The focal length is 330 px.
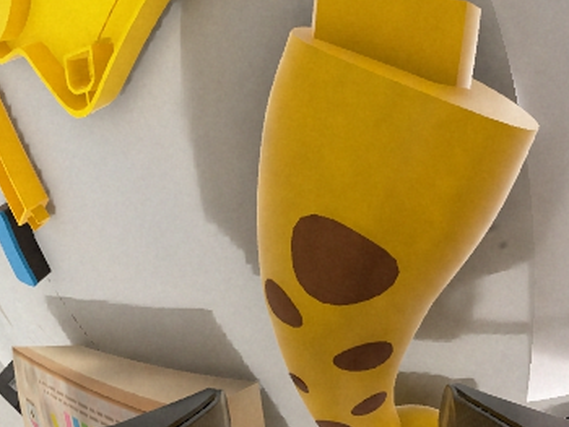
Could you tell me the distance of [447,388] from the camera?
0.208ft

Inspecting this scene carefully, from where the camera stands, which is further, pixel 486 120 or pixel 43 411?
pixel 43 411

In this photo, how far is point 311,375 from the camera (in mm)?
72

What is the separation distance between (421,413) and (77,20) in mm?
195

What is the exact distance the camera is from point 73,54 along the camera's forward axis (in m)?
0.080

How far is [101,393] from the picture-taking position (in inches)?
4.42

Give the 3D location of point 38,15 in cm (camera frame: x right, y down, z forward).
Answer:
(-10.3, -7.5, 8.9)

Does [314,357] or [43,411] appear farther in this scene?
[43,411]

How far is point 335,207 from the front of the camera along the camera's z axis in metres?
0.040

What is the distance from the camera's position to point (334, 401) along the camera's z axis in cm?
7.7

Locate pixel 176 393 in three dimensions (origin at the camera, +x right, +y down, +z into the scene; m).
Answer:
(-0.049, 0.079, 0.125)

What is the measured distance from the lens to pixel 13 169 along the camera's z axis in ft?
0.386

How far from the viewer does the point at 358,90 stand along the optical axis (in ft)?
0.107

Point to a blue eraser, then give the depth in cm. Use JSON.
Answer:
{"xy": [25, 260], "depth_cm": 15.2}

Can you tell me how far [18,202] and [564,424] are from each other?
0.683ft

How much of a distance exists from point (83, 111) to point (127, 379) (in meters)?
0.128

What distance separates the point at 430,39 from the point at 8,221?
208 millimetres

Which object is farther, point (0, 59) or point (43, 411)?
point (43, 411)
